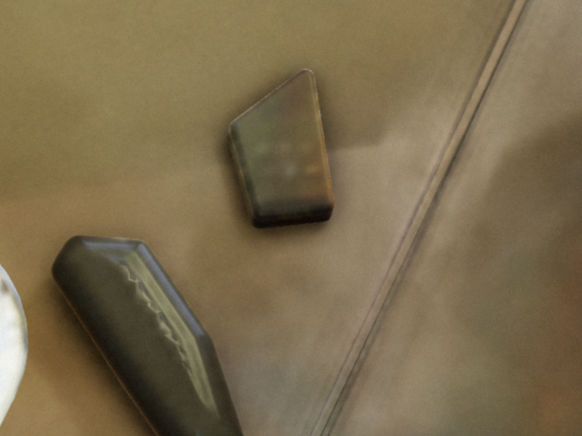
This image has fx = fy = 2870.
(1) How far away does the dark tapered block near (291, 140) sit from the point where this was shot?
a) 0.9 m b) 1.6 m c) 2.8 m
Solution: b)
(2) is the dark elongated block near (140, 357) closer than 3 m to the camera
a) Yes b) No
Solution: a)
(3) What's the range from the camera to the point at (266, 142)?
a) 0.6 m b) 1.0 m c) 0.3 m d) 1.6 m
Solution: d)
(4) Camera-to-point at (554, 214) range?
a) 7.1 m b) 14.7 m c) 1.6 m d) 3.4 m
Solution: c)
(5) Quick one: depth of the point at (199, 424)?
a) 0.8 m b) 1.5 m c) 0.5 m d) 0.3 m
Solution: b)
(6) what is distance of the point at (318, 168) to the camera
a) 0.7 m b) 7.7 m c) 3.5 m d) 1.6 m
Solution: d)
